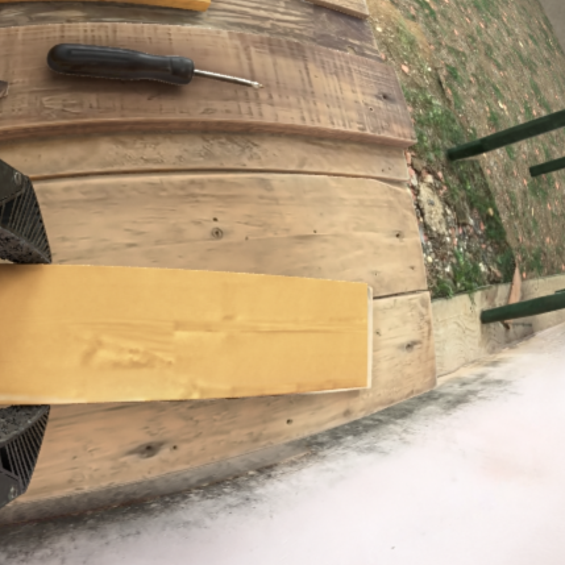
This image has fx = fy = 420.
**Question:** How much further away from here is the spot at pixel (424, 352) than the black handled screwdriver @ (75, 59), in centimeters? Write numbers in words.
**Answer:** Sixteen centimetres

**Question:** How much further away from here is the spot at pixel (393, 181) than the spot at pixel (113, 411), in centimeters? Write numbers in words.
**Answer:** Fourteen centimetres

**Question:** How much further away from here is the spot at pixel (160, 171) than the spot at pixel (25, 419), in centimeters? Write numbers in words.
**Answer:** Twelve centimetres

